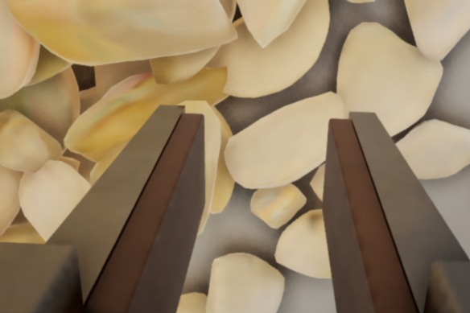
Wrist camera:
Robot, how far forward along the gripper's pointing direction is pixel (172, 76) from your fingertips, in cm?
Approximately 5.7 centimeters.
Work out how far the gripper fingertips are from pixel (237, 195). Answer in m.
Approximately 0.094 meters.
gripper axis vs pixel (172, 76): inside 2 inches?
Yes.
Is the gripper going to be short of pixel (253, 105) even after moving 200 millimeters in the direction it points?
No.
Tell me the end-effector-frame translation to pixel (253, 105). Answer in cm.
Left: 0.5 centimeters, down: 1.6 centimeters, forward: 8.0 centimeters.
